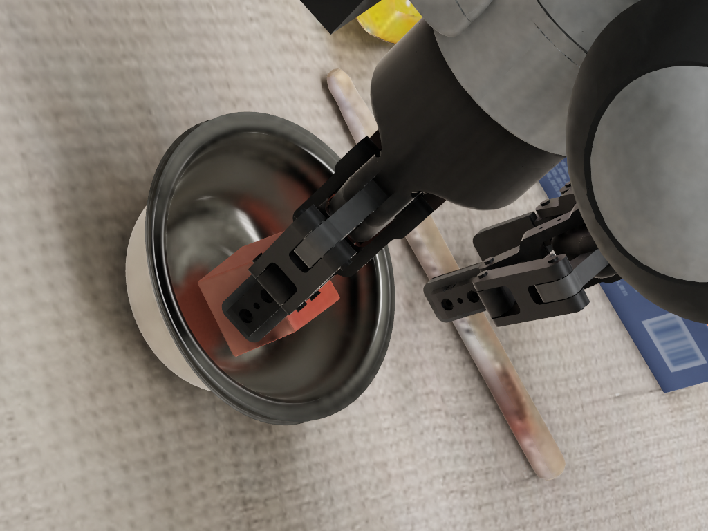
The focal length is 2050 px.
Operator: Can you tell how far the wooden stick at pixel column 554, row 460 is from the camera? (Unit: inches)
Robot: About 41.1 inches from the camera.
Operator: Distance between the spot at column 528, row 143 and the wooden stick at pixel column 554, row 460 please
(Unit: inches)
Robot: Looks like 13.7 inches.
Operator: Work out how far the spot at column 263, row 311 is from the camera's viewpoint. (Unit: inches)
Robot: 32.6 inches.
